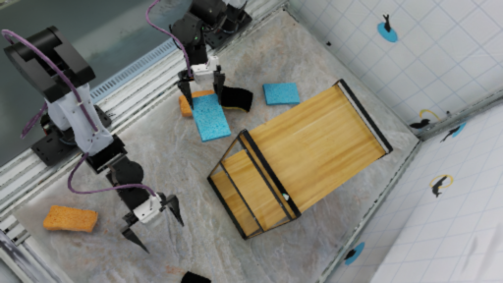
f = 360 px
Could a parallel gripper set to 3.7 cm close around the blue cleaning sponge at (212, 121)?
nope
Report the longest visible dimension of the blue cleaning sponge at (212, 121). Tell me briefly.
About 12.1 cm.
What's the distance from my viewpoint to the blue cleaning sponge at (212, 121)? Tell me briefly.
Estimated at 92.7 cm.
